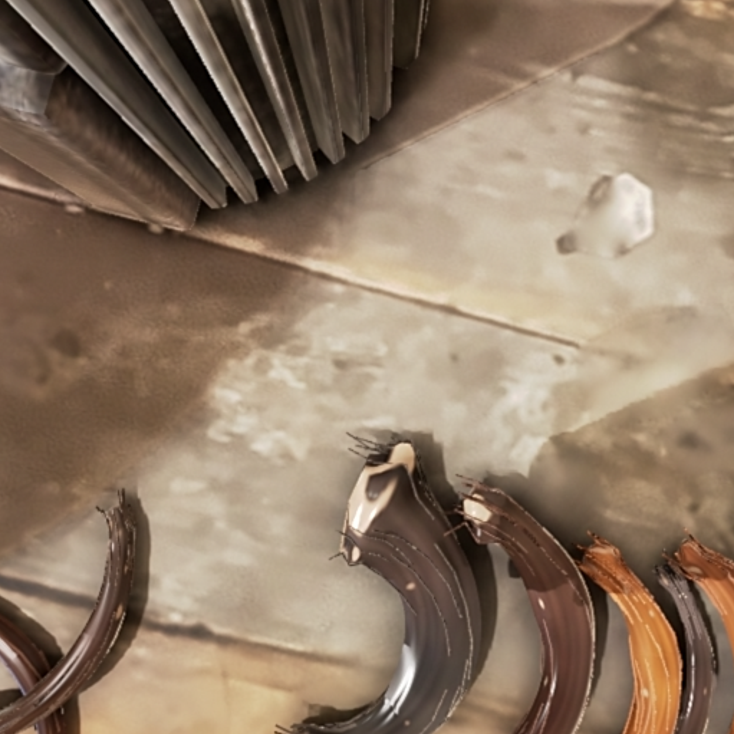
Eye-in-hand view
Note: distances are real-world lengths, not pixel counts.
The distance separating pixel x=466, y=674 and pixel x=125, y=9 is roughly 0.164 m.
The depth of pixel x=378, y=450 is 0.130 m.
Pixel x=203, y=163 has a depth from the camera of 0.121 m.
From the camera, pixel x=466, y=674 is more distant than pixel x=280, y=40 by 0.031 m.
Measured from the camera, the closer of pixel x=125, y=9 and pixel x=652, y=678 is pixel x=125, y=9.
The distance from the camera to pixel x=493, y=526 is 0.124 m.
The actual distance between pixel x=652, y=678 and pixel x=378, y=450 is close to 0.101 m.
